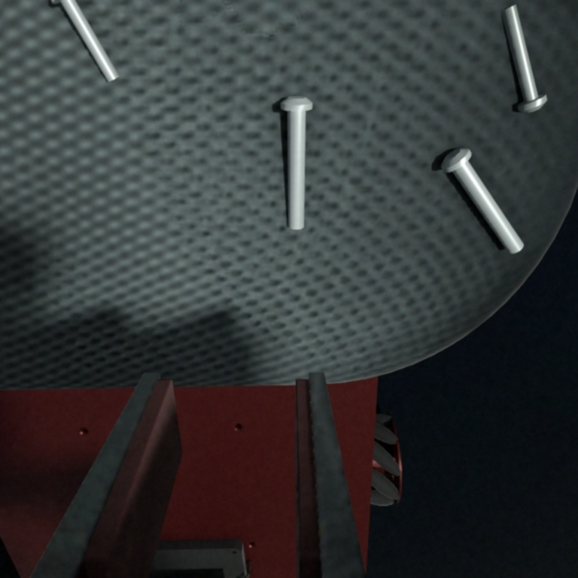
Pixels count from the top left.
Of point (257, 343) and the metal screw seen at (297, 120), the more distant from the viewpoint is point (257, 343).
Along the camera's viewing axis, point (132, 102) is 4.6 inches out.
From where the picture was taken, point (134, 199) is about 5.1 inches away.
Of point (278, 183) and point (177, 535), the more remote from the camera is point (177, 535).
